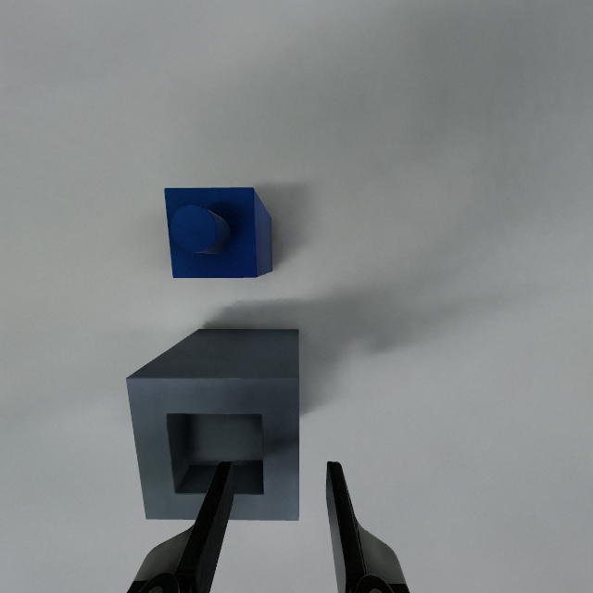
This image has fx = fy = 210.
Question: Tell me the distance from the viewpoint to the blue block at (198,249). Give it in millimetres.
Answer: Roughly 89 millimeters.

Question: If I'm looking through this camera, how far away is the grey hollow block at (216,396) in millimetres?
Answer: The depth is 109 millimeters.

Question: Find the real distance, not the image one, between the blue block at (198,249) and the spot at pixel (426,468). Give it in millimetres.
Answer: approx 284 millimeters

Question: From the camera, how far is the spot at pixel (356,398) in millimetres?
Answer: Depth: 198 millimeters.

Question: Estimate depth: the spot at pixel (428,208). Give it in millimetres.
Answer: 170 millimeters from the camera.

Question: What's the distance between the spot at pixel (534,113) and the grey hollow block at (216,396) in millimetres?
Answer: Around 296 millimeters, point to point.

